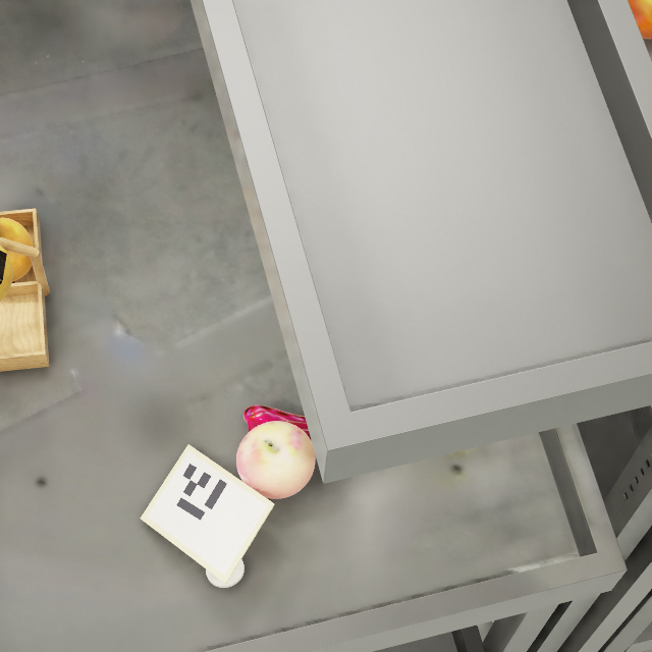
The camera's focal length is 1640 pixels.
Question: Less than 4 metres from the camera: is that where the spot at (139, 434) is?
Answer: yes

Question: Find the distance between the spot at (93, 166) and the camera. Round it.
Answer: That's 1.9 metres.

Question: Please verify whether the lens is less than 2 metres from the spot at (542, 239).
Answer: yes

